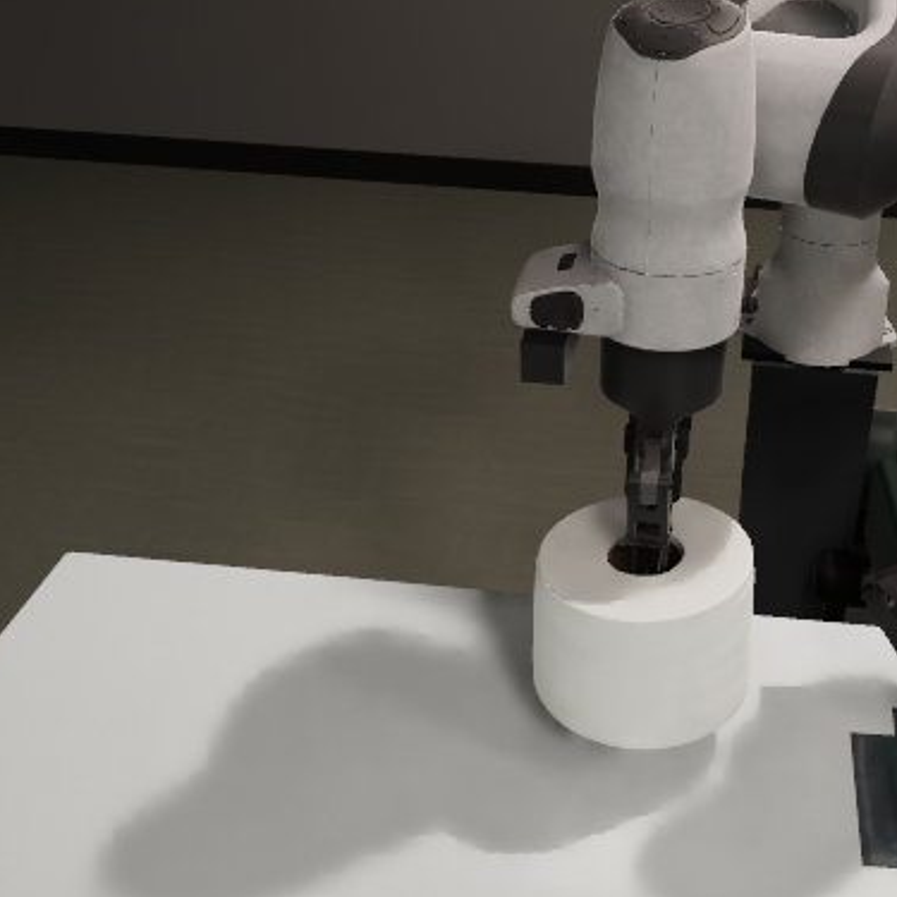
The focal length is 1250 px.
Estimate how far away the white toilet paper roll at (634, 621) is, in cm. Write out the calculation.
True span ≈ 13.4 cm
Edges: (533, 621), (752, 621)
Span in the image = 752 − 533 = 219 px
Distance from the camera = focal length × true span / span in the image = 1250 × 13.4 / 219 = 76.5 cm
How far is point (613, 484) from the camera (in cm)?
237.7
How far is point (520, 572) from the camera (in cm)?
214.1
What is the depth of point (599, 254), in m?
0.692
